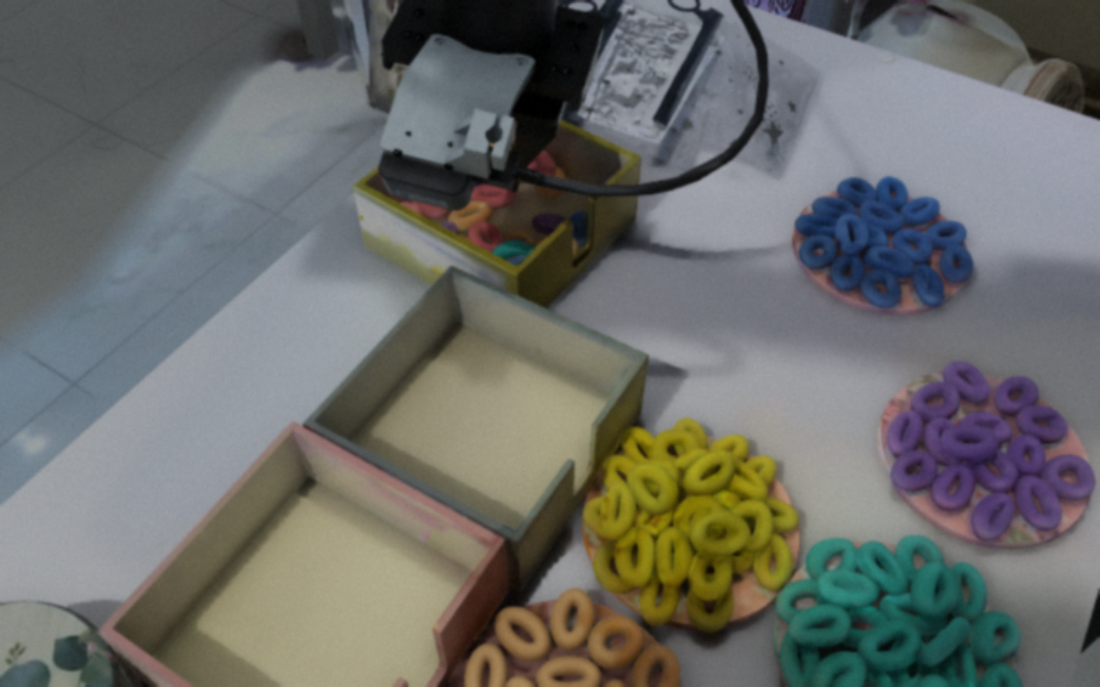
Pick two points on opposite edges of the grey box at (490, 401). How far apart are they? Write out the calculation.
Real size ≈ 12.3 cm
Edges: (394, 326), (592, 481)
Apparent size = √((592 - 394)² + (481 - 326)²) = 251 px
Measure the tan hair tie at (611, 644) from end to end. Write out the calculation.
Real size ≈ 2.4 cm
Edges: (590, 655), (641, 629)
Apparent size = √((641 - 590)² + (655 - 629)²) = 57 px
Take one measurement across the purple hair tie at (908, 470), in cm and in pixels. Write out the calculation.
Real size ≈ 2.2 cm
Edges: (890, 470), (938, 470)
Apparent size = 938 - 890 = 48 px
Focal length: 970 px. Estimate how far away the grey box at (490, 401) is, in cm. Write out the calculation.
Depth = focal length · real size / apparent size = 970 · 12.3 / 251 = 47.5 cm
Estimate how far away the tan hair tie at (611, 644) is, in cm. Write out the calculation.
Depth = focal length · real size / apparent size = 970 · 2.4 / 57 = 40.8 cm
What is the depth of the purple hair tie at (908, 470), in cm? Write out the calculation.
Depth = focal length · real size / apparent size = 970 · 2.2 / 48 = 44.5 cm
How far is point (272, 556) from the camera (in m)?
0.439
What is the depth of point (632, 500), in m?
0.436
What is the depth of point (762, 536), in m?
0.433
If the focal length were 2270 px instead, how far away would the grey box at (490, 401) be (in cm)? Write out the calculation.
Depth = focal length · real size / apparent size = 2270 · 12.3 / 251 = 111.2 cm
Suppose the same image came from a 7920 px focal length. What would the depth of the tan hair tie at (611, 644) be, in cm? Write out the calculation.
Depth = focal length · real size / apparent size = 7920 · 2.4 / 57 = 333.5 cm
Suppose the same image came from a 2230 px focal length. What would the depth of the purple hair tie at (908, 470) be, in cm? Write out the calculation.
Depth = focal length · real size / apparent size = 2230 · 2.2 / 48 = 102.2 cm
